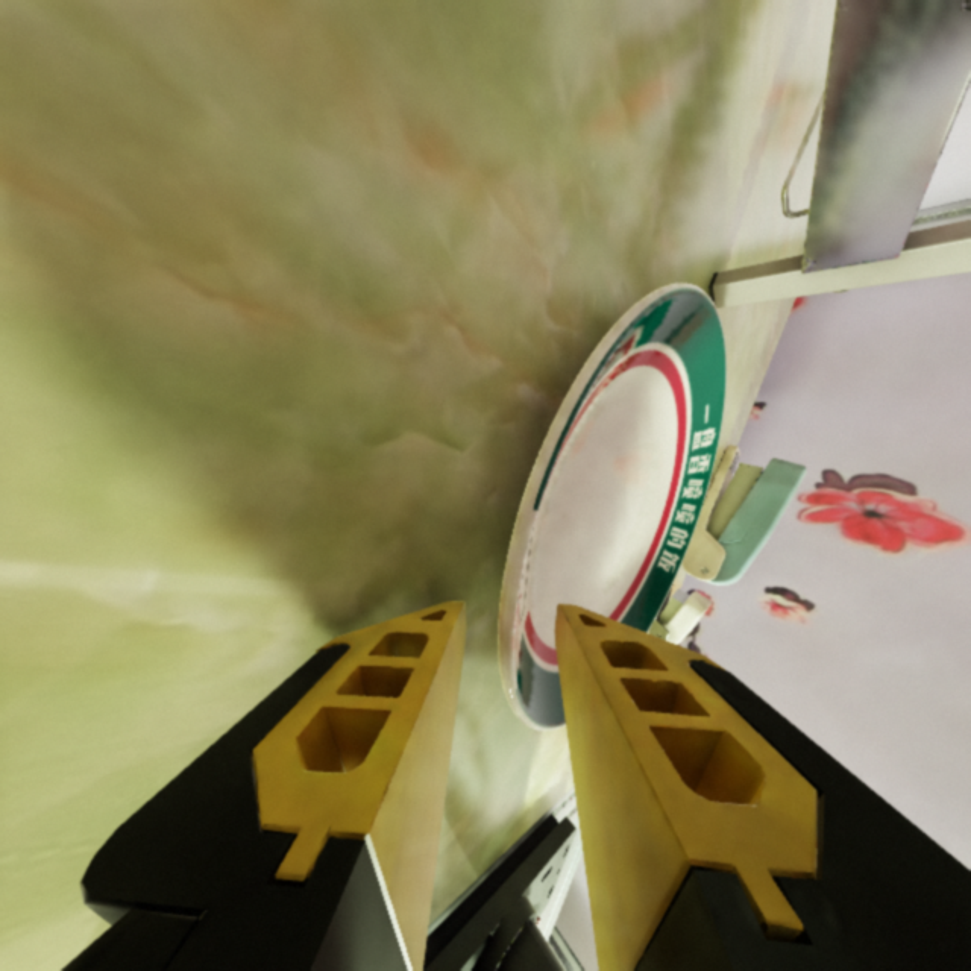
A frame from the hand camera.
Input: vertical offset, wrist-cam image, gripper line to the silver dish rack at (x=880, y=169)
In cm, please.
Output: 13.5 centimeters up
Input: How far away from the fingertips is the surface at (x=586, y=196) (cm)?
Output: Approx. 13.4 centimeters
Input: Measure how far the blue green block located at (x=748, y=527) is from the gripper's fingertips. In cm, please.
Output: Approx. 33.4 centimeters
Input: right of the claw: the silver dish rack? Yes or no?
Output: Yes
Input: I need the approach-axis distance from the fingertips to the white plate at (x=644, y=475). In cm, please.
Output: Approx. 9.8 centimeters
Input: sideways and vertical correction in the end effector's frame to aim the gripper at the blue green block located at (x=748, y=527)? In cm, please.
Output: 24.4 centimeters right, then 8.3 centimeters down
